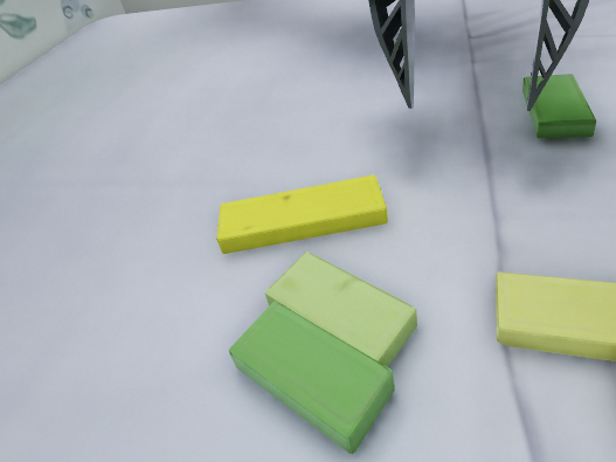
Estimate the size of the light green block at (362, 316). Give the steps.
Real span ≈ 6.2 cm
Endpoints: (283, 274), (407, 340)
Span in pixels = sqrt((407 - 283)^2 + (340 - 274)^2) = 140 px
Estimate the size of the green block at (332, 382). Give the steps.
Real span ≈ 6.1 cm
Endpoints: (252, 322), (377, 417)
Span in pixels = sqrt((377 - 252)^2 + (417 - 322)^2) = 157 px
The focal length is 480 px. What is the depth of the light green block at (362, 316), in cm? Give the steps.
Distance = focal length * real span / span in pixels = 480 * 6.2 / 140 = 21.3 cm
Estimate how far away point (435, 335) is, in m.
0.20
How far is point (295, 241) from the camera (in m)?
0.26
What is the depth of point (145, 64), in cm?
50.9
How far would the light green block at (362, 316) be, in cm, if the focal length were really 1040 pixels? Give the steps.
Distance = focal length * real span / span in pixels = 1040 * 6.2 / 140 = 46.1 cm
